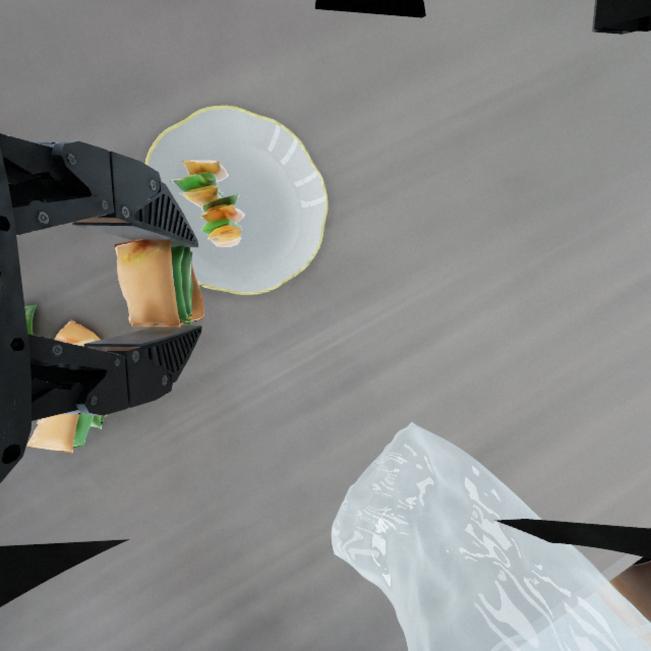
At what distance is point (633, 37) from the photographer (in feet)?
1.127

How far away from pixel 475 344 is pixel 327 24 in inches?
14.22

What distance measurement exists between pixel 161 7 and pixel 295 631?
654 millimetres

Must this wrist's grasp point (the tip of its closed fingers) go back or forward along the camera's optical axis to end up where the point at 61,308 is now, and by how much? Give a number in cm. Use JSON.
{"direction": "forward", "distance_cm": 7.5}

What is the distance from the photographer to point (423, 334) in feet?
1.114

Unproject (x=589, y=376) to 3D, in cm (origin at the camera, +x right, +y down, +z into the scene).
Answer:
(35.0, 6.8, 39.4)

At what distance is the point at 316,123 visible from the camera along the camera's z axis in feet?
0.948

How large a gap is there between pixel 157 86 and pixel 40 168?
24.7 cm

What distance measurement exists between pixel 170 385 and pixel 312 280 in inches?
7.24

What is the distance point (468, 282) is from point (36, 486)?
487mm

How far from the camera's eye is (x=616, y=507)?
435 mm

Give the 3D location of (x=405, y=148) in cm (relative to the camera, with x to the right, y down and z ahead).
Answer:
(8.3, -18.4, 30.9)

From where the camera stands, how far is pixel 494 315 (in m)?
0.355

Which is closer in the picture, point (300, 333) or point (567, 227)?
point (300, 333)

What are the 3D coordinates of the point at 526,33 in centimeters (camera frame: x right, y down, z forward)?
(21.5, -31.3, 31.8)

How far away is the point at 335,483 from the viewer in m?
0.342

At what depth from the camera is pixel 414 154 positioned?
0.311 m

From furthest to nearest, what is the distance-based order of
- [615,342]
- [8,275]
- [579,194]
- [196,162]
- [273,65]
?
[615,342]
[579,194]
[273,65]
[196,162]
[8,275]

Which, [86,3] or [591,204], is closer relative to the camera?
[86,3]

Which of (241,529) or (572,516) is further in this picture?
(572,516)

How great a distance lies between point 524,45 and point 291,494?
21.75 inches

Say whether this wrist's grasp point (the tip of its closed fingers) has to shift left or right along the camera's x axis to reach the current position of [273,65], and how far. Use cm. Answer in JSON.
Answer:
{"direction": "right", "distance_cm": 4.5}

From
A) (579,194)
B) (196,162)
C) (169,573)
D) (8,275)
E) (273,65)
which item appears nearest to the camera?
(8,275)

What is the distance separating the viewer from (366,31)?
287 mm

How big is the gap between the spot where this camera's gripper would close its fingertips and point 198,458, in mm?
203

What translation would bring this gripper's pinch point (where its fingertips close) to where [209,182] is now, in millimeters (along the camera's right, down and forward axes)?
(0, -90, 47)

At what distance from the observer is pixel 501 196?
33.7 cm
